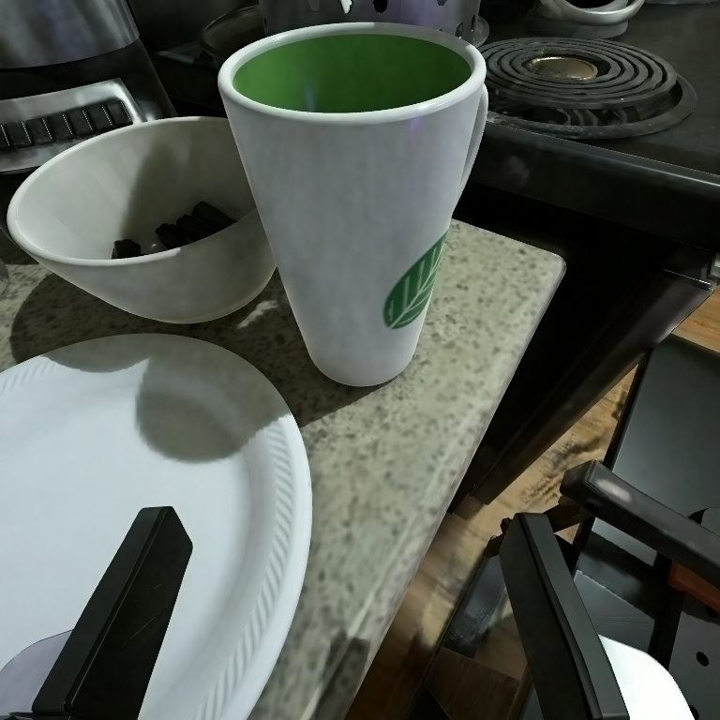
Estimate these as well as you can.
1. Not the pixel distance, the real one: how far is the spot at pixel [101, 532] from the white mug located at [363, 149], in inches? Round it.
8
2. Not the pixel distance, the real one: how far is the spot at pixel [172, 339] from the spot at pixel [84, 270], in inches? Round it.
2
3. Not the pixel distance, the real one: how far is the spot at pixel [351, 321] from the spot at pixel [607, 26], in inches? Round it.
22
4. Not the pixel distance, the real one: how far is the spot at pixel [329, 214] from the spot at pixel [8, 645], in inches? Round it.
8
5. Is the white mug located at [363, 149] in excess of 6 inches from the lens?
no
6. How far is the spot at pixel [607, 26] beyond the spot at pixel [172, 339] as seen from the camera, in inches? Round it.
8
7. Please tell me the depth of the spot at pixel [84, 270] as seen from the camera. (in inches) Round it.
7
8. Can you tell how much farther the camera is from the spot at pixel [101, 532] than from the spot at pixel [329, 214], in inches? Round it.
2
